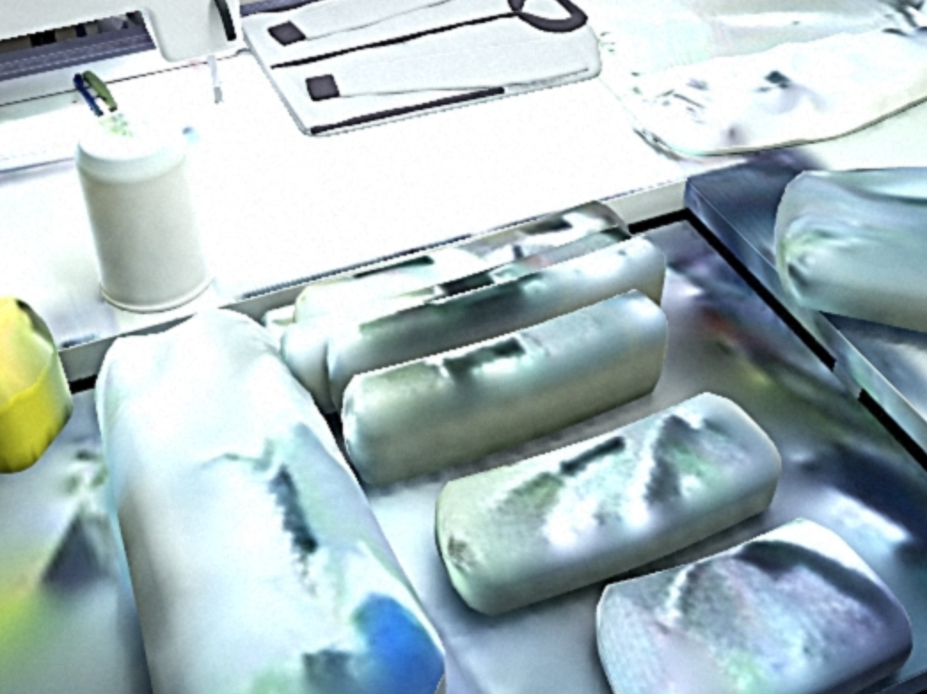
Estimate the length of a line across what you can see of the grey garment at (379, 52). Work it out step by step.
Physical size ~ 38.6 cm
Opposite edges: (266, 77), (582, 9)
Size in pixels = sqrt((582 - 266)**2 + (77 - 9)**2) = 323 px
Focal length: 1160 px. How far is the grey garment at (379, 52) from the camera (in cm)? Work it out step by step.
Distance from the camera = focal length * physical size / size in pixels = 1160 * 38.6 / 323 = 138.6 cm
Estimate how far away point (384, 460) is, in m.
0.898
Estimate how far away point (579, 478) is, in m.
0.854
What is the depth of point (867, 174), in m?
1.034
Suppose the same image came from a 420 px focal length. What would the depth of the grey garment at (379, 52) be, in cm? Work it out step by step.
Distance from the camera = focal length * physical size / size in pixels = 420 * 38.6 / 323 = 50.2 cm
